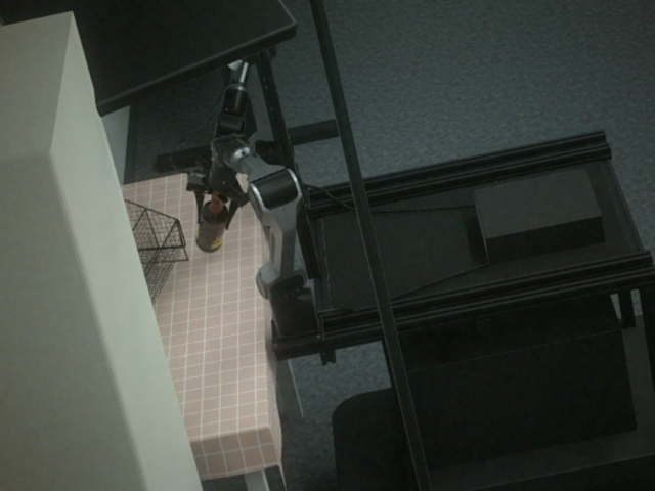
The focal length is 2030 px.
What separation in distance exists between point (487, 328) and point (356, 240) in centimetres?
50.8

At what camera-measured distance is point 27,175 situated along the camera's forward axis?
120.19 inches

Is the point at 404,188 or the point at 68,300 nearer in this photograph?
the point at 68,300

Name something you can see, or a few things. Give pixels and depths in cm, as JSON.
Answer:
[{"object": "black wire rack", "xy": [139, 250], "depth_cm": 461.8}, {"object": "seasoning bottle", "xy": [213, 218], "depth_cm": 453.2}]

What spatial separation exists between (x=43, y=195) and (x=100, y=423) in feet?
1.39

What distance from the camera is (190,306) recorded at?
179.13 inches

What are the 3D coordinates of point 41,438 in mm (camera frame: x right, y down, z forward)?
(-463, 312, 3286)

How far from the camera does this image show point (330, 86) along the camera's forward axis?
138.56 inches

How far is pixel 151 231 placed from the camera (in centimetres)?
489.3

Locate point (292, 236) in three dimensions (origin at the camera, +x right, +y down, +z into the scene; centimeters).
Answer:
(-7.1, -1.8, 410.7)

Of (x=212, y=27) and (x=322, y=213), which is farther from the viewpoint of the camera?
(x=322, y=213)

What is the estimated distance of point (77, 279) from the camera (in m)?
3.15

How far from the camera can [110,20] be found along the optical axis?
365.2 cm

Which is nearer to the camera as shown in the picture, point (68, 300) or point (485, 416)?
point (68, 300)

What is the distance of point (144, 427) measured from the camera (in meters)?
3.42

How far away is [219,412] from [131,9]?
0.92 meters

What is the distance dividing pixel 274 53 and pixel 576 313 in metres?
0.92

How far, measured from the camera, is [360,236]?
15.455 feet
